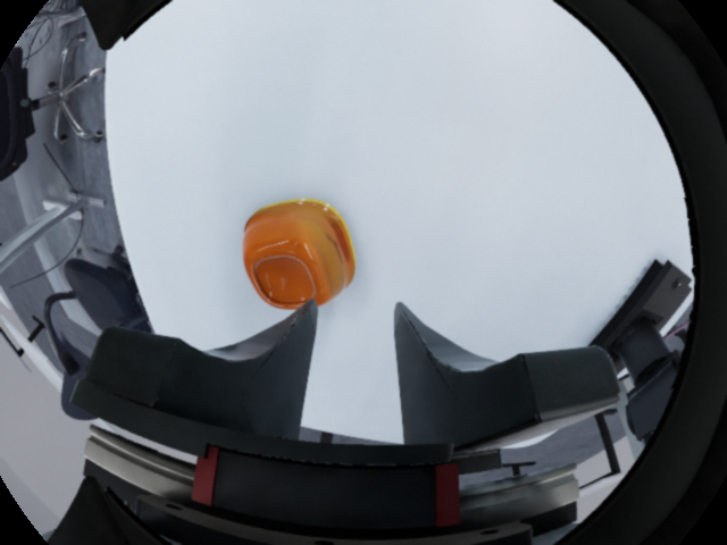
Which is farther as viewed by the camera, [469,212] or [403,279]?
[403,279]

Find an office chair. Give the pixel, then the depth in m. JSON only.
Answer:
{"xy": [82, 133], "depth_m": 0.758}

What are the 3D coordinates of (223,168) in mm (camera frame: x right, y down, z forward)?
(-118, -87, 211)

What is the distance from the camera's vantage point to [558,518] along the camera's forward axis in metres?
0.023

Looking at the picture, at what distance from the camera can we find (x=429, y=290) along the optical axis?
266 millimetres

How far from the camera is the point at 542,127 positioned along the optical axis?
0.546ft

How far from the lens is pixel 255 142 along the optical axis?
19.7 centimetres

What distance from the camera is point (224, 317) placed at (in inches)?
12.65

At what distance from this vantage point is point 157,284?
0.995 feet

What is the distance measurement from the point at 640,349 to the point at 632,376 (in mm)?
35

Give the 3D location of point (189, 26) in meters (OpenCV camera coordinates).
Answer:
(-0.137, -0.193, 0.136)

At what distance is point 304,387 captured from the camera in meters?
0.124

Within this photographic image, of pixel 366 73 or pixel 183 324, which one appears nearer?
pixel 366 73

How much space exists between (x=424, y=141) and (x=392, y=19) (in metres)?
0.092

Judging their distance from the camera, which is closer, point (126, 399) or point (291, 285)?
point (126, 399)

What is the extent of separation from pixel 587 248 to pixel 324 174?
25.3cm

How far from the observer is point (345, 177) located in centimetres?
21.0

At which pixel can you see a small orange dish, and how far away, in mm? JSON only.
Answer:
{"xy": [304, 237], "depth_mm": 199}

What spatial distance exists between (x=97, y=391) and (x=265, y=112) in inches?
8.25
